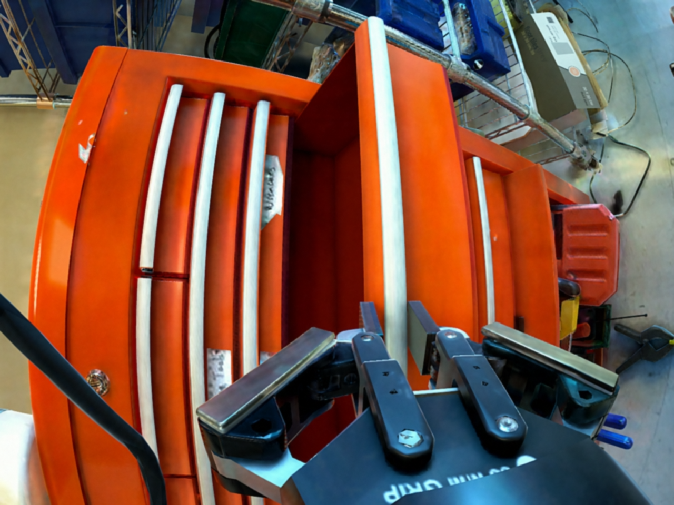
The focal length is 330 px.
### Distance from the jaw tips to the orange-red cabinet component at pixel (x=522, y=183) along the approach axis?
29.4 centimetres forward.

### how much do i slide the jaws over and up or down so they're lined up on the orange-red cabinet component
Translate 25.9 centimetres to the right and 7.0 centimetres up.

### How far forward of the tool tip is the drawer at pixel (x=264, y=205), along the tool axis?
Around 15.7 centimetres to go.

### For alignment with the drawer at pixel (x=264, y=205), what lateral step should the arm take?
Best guess: 9.2 centimetres to the left.

